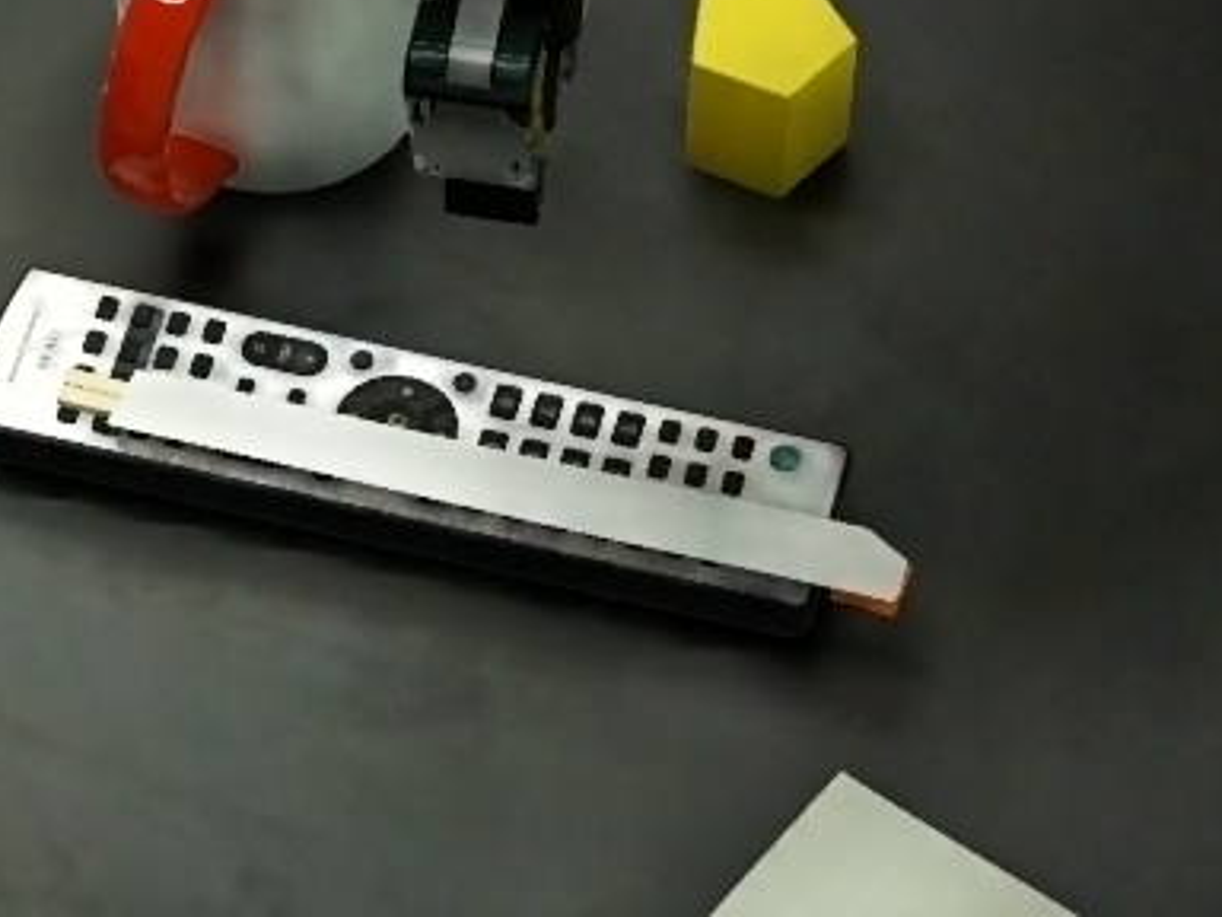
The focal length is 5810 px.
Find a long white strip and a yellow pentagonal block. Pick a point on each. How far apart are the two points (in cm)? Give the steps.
Long white strip: at (186, 409), depth ≈ 135.7 cm
Yellow pentagonal block: at (762, 141), depth ≈ 141.1 cm
Gap in the image plane ≈ 15.3 cm
Depth gap = 141.1 − 135.7 = 5.4 cm
Total distance = √(gap in the image plane² + depth gap²) = √(15.3² + 5.4²) = 16.2 cm
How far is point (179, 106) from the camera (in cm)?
140.8
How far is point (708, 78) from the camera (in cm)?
140.2
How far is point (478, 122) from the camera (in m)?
1.202
